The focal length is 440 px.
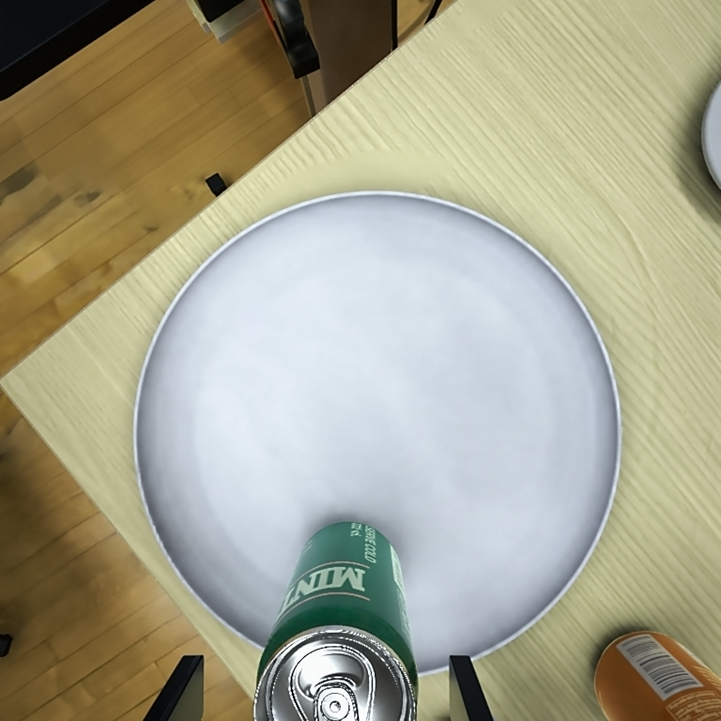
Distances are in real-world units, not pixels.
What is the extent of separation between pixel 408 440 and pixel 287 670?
0.419 feet

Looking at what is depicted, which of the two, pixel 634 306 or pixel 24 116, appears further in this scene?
pixel 24 116

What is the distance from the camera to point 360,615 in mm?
152

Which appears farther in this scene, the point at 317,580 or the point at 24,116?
the point at 24,116

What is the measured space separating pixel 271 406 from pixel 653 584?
241 millimetres

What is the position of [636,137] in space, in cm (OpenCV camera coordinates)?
(16.0, -13.0, 25.3)

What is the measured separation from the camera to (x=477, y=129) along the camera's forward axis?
0.838ft

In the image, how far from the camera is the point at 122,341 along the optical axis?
10.14 inches

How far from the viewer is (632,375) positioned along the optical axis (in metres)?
0.25

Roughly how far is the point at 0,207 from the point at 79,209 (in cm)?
18.5

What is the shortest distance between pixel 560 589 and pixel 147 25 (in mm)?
1313

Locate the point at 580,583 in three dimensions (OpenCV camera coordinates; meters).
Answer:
(0.126, 0.128, 0.250)

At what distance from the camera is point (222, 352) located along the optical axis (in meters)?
0.25

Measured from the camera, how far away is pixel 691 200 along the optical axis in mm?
252

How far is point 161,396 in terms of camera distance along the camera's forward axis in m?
0.25

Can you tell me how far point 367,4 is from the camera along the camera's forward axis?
17.81 inches

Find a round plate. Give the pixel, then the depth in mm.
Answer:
[498, 489], 248 mm

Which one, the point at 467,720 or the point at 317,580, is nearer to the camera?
the point at 467,720
